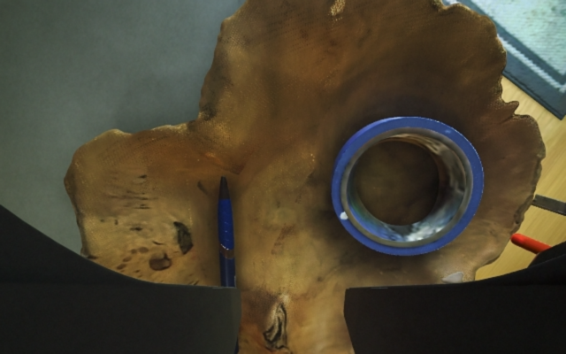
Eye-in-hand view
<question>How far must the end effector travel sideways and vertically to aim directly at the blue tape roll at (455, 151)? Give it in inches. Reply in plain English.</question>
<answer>The in-plane displacement between the gripper axis and the blue tape roll at (455, 151) amounts to 4.1 inches right and 1.6 inches up.</answer>
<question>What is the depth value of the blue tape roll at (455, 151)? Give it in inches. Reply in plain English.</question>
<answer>The depth of the blue tape roll at (455, 151) is 6.1 inches.</answer>
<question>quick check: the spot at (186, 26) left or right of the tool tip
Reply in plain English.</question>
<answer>To center on the spot at (186, 26), the arm must translate left.</answer>
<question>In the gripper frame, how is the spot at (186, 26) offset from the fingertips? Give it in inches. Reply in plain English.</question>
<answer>In the end effector's own frame, reaching the spot at (186, 26) takes a move of 2.8 inches left, 4.7 inches up and 4.9 inches forward.</answer>
